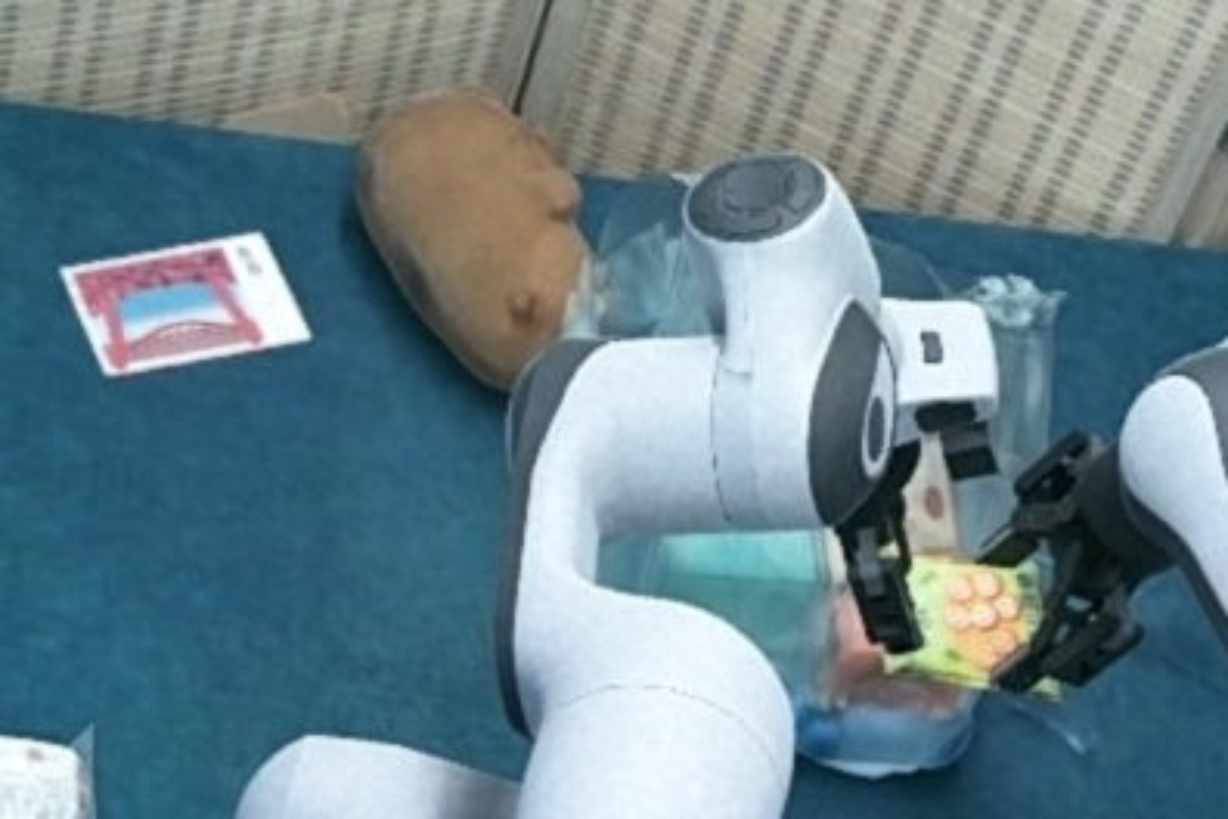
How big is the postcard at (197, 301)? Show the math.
Physical span ≈ 13.9 cm
Edge pixels: (84, 323), (285, 285)
Span in pixels = √((285 - 84)² + (323 - 285)²) = 205 px
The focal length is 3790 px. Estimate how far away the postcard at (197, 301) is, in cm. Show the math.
Distance from the camera = focal length · physical span / span in pixels = 3790 · 13.9 / 205 = 257.0 cm
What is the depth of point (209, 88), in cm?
276.5
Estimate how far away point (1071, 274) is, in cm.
278.3
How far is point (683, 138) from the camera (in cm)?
293.3
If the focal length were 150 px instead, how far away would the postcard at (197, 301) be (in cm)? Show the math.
Distance from the camera = focal length · physical span / span in pixels = 150 · 13.9 / 205 = 10.2 cm
